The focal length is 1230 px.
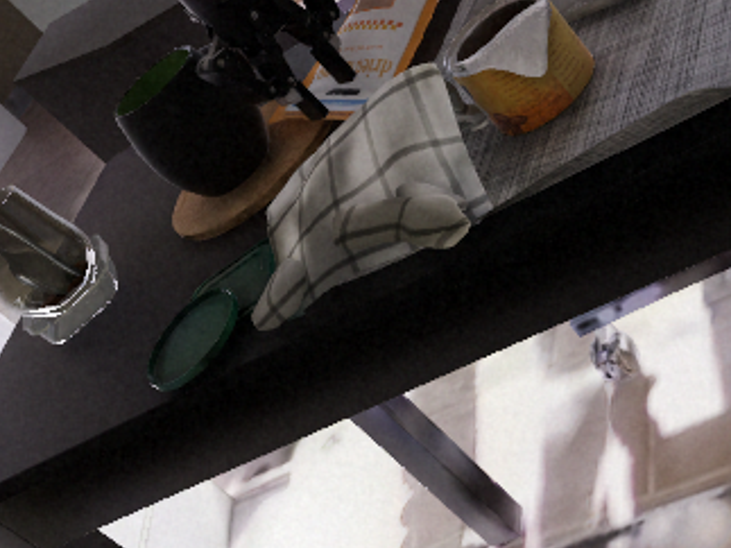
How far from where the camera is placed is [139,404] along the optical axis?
0.948m

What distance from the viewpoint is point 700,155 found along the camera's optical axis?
691 mm

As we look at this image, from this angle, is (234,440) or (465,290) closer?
(465,290)

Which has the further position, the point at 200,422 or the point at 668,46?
the point at 200,422

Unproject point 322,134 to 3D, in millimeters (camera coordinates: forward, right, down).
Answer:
(1060, -36, -119)

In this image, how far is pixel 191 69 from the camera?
1041 millimetres

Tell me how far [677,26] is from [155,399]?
0.462 metres

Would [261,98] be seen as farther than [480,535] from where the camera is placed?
No

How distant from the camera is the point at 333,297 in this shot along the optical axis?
85.7cm

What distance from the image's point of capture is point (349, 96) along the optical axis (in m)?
1.069

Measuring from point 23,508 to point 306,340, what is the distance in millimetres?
348

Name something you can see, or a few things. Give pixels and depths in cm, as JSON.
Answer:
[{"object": "open orange container", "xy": [532, 96], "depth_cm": 80.1}, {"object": "white checkered cloth", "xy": [417, 189], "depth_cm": 78.3}, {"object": "clear glass", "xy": [30, 263], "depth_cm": 109.2}, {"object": "clear container", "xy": [84, 297], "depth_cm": 111.6}, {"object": "dark mug", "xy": [193, 134], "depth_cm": 104.1}]

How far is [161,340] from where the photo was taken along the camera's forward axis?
971mm

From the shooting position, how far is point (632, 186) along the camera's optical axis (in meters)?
0.715

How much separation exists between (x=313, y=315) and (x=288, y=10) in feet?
0.867

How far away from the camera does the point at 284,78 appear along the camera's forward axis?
3.208ft

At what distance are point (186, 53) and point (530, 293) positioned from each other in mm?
431

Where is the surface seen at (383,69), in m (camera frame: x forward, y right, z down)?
(1.051, 0.015, -0.175)
